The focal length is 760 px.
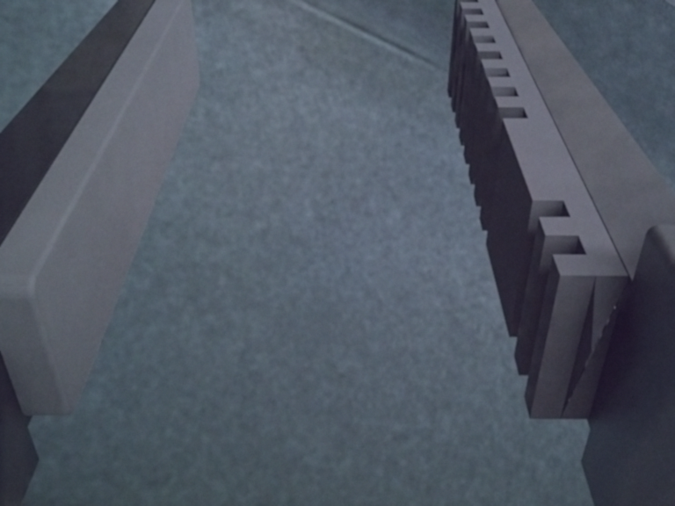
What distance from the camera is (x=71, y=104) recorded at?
61mm

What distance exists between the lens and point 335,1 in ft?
3.79

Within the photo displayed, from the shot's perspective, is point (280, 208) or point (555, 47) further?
point (280, 208)

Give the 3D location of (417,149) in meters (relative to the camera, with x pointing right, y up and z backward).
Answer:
(0.122, 0.158, -1.170)

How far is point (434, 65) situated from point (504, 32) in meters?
1.17

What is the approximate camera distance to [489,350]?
1166 millimetres

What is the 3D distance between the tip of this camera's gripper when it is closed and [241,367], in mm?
952

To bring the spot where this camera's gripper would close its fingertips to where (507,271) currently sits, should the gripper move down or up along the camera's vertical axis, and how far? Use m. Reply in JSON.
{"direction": "down", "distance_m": 0.027}

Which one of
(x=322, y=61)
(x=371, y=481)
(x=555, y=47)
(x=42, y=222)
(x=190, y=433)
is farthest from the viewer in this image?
(x=322, y=61)

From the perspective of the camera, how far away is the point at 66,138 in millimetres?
57

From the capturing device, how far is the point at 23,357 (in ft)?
0.15

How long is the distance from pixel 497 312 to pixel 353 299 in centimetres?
24.3

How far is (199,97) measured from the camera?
41.39 inches

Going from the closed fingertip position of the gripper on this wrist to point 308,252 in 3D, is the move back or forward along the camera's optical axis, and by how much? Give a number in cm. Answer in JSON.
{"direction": "forward", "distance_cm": 98.7}

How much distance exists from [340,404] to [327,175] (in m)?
0.33

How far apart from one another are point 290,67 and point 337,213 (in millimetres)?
223

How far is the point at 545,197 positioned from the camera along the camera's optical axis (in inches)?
1.98

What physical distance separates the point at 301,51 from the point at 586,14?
1.816ft

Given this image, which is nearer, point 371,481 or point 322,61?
point 371,481

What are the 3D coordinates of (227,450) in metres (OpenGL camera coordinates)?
(-0.143, -0.257, -0.994)

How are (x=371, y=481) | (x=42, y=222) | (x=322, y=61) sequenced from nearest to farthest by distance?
(x=42, y=222)
(x=371, y=481)
(x=322, y=61)

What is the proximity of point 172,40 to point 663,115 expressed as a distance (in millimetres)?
1449

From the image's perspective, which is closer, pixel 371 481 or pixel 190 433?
pixel 190 433

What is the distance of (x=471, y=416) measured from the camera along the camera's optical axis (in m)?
1.14

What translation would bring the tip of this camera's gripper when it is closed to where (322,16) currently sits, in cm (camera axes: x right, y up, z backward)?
(-2.2, 32.9, -105.2)

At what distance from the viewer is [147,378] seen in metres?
0.97

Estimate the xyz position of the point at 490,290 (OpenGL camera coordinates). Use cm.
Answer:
(23.7, -5.8, -118.3)
